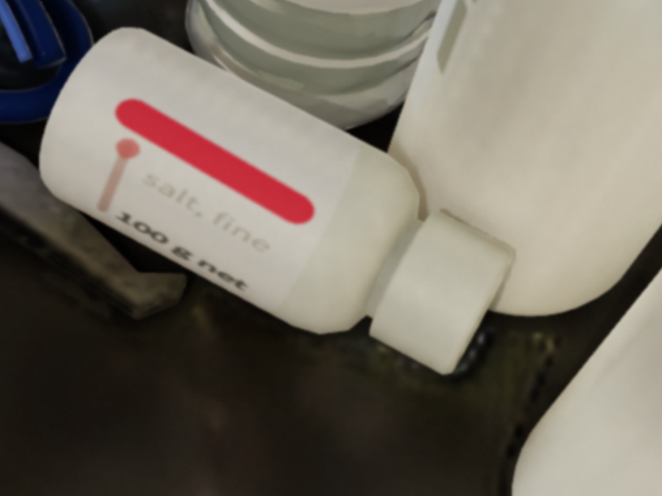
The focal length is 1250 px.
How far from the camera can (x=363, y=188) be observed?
25.9 centimetres

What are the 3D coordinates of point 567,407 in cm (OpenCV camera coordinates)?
(4.6, 3.1, 24.4)

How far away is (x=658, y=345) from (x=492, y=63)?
66 mm

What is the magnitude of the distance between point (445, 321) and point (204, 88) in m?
0.07

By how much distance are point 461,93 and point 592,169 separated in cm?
3.0

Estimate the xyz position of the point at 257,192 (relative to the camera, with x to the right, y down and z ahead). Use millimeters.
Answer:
(-15, -11, 258)

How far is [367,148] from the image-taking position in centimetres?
26.9

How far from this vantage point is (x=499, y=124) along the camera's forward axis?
24.5 centimetres

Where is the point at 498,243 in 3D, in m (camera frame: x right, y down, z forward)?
(0.036, -0.001, 0.268)

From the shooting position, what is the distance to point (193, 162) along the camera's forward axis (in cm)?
26.1

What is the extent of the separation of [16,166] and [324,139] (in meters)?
0.08

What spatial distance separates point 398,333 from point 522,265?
3.4cm

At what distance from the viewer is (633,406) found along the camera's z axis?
20.9cm

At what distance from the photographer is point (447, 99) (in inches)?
10.11

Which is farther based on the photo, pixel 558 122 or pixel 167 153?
pixel 167 153

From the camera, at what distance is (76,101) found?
10.45 inches

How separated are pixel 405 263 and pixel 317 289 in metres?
0.02

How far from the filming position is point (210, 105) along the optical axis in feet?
0.87

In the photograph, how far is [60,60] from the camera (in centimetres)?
30.1

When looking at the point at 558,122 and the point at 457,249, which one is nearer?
the point at 558,122

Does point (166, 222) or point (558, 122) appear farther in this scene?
point (166, 222)
